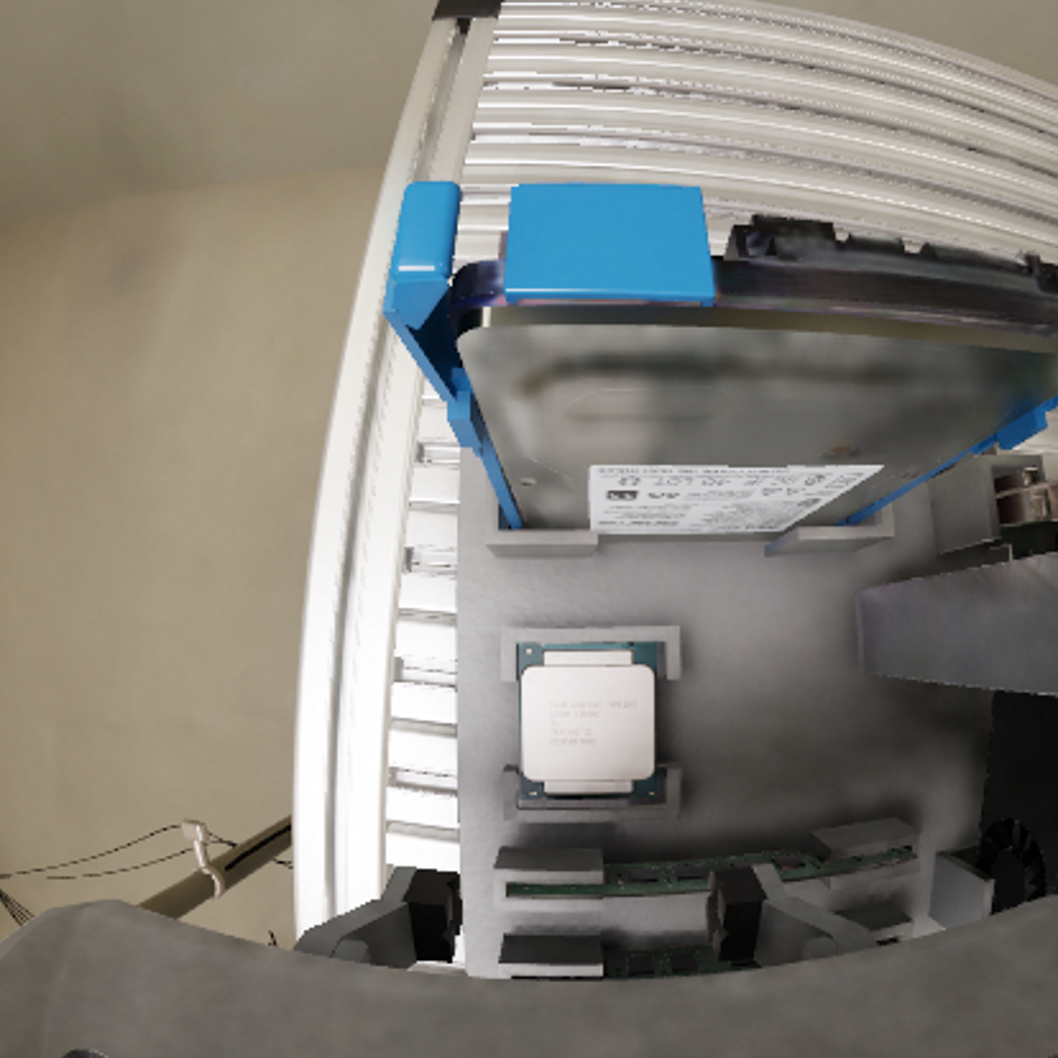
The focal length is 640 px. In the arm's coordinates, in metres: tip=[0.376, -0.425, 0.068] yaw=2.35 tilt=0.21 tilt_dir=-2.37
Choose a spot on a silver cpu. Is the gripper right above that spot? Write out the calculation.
Silver cpu: at (578, 711)
Spot straight below the gripper: (582, 816)
Gap right in the image ~ -0.002 m
Gap up in the image ~ 0.040 m
Image right, in the arm's axes = (cos(yaw), sin(yaw)) = (cos(2.35), sin(2.35)) = (-0.703, 0.711)
Image up, in the arm's axes = (-sin(yaw), cos(yaw)) = (-0.711, -0.703)
Move = gap right * image right + gap up * image up = -0.002 * (-0.703, 0.711) + 0.040 * (-0.711, -0.703) = (-0.027, -0.030) m
New position = tip + move = (0.376, -0.425) + (-0.027, -0.030) = (0.349, -0.455) m
Length of the move = sqrt((-0.027)**2 + (-0.030)**2) = 0.040 m
Lined up (within 0.02 m)? 0.040 >= 0.02, so no
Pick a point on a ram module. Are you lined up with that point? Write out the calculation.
Ram module: at (693, 875)
Spot straight below the gripper: (582, 816)
Gap right in the image ~ 0.035 m
Gap up in the image ~ -0.016 m
Image right, in the arm's axes = (cos(yaw), sin(yaw)) = (cos(2.35), sin(2.35)) = (-0.703, 0.711)
Image up, in the arm's axes = (-sin(yaw), cos(yaw)) = (-0.711, -0.703)
Move = gap right * image right + gap up * image up = 0.035 * (-0.703, 0.711) + (-0.016) * (-0.711, -0.703) = (-0.013, 0.036) m
New position = tip + move = (0.376, -0.425) + (-0.013, 0.036) = (0.363, -0.389) m
Length of the move = sqrt((-0.013)**2 + 0.036**2) = 0.038 m
Lined up (within 0.02 m)? 0.038 >= 0.02, so no
